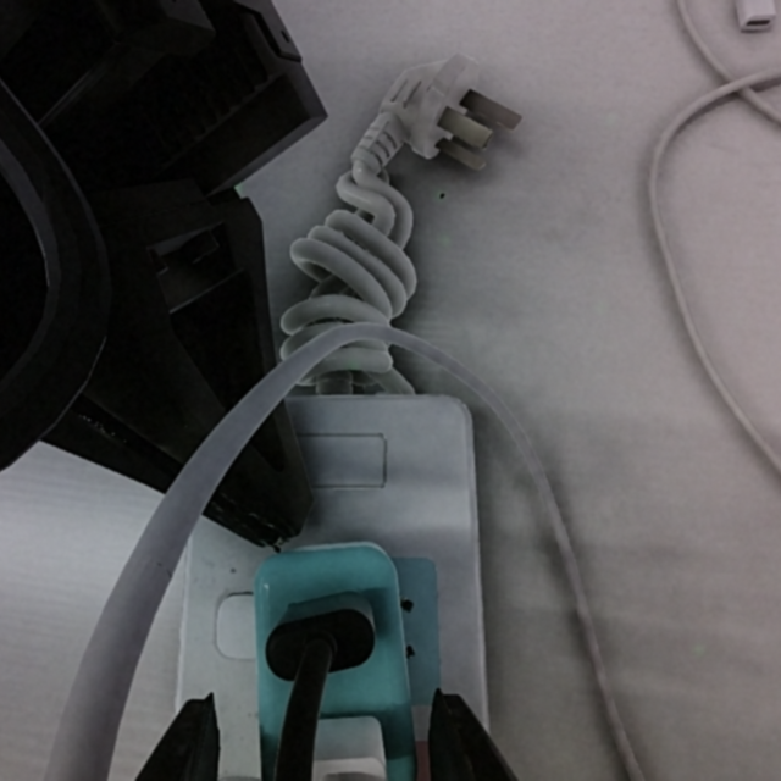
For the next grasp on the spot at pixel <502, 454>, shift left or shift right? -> right
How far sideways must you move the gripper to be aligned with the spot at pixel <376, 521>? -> right by 1.3 cm
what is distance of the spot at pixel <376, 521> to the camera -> around 13.8 cm
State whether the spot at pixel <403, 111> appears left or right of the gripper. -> right
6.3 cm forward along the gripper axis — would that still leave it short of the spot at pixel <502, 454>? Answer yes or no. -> yes
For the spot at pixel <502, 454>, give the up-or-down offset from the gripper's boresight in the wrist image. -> up by 0.6 cm
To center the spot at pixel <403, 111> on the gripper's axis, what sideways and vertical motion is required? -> right by 2.5 cm; up by 10.7 cm
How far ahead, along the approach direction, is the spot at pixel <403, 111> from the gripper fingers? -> around 13.5 cm
